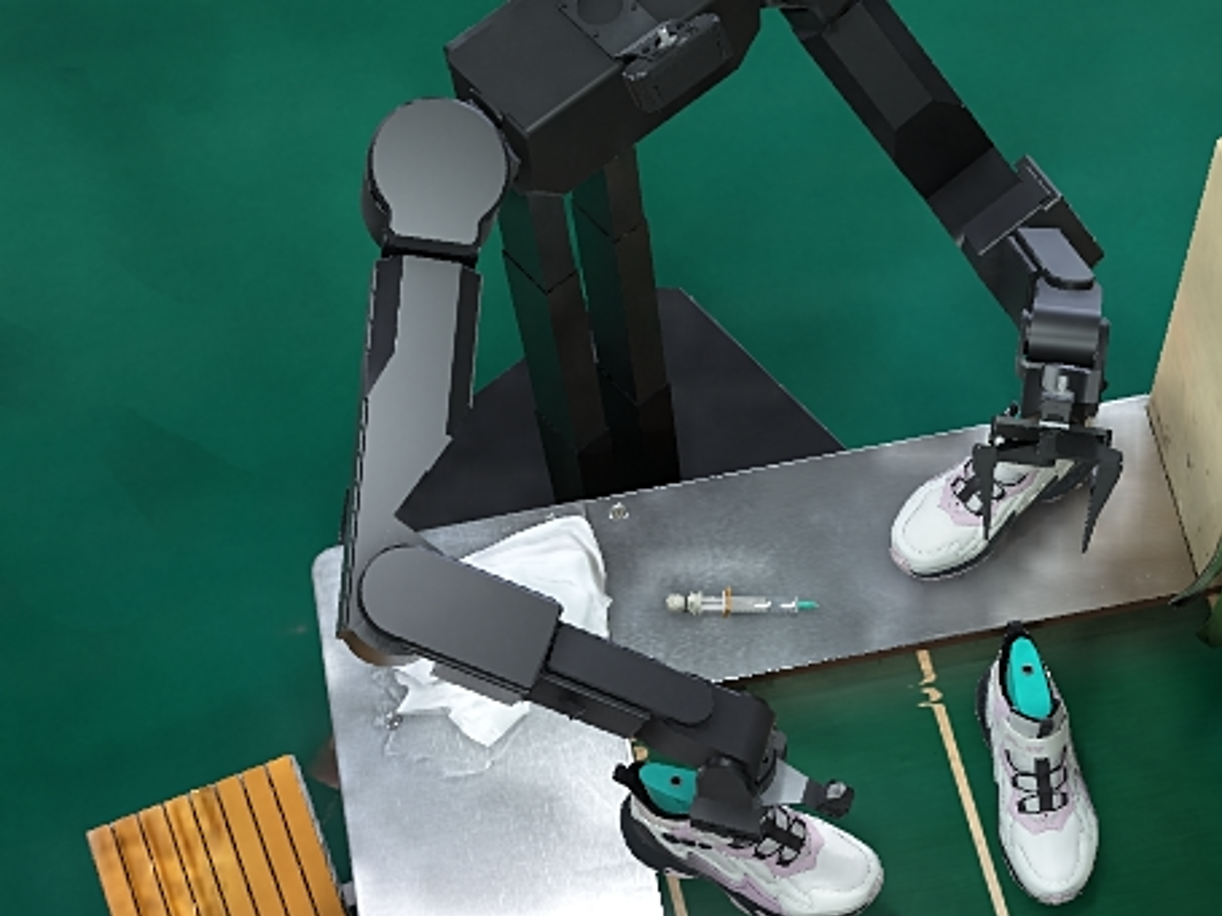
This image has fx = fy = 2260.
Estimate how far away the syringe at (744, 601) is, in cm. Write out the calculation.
Actual size ≈ 13.4 cm
Opposite edges: (668, 607), (797, 597)
Size in pixels = sqrt((797 - 668)^2 + (607 - 597)^2) = 129 px
Depth = focal length * actual size / size in pixels = 2260 * 13.4 / 129 = 234.8 cm
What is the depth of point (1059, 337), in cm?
191.9
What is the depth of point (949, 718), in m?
2.341
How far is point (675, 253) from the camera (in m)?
3.481
